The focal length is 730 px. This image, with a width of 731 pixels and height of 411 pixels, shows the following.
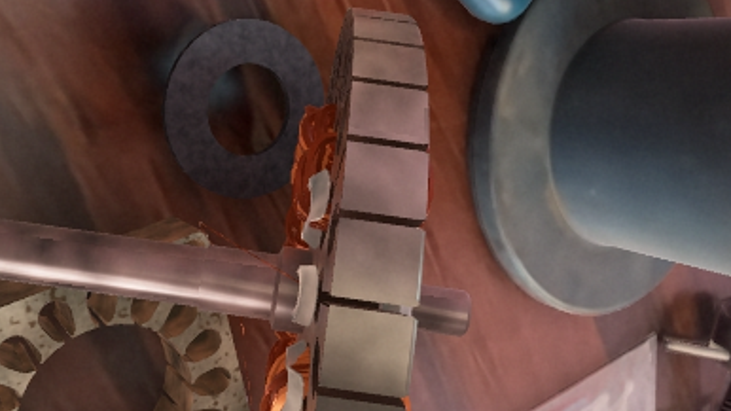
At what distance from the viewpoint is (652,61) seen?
252mm

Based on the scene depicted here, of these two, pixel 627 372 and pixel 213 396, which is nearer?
pixel 213 396

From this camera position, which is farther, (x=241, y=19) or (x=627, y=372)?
(x=627, y=372)

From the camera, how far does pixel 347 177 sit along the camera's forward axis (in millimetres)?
108

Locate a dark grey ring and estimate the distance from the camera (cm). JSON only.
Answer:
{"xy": [199, 163], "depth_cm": 20.0}

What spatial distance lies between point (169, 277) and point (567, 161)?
0.17 metres

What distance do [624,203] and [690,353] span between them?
0.13 m

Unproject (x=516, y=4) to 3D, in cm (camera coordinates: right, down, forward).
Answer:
(4.8, -6.5, 23.7)

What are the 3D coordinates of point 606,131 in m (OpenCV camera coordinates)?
(0.081, -0.026, 0.257)

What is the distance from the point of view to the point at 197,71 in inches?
7.65

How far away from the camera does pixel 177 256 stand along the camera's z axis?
15.8cm

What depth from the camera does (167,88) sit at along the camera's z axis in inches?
7.49

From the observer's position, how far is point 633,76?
0.25 metres

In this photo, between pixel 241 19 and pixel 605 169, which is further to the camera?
pixel 605 169

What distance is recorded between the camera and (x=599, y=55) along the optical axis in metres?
0.27

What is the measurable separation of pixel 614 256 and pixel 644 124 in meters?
0.08

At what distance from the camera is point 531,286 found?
0.28 m

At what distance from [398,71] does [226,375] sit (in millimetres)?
115
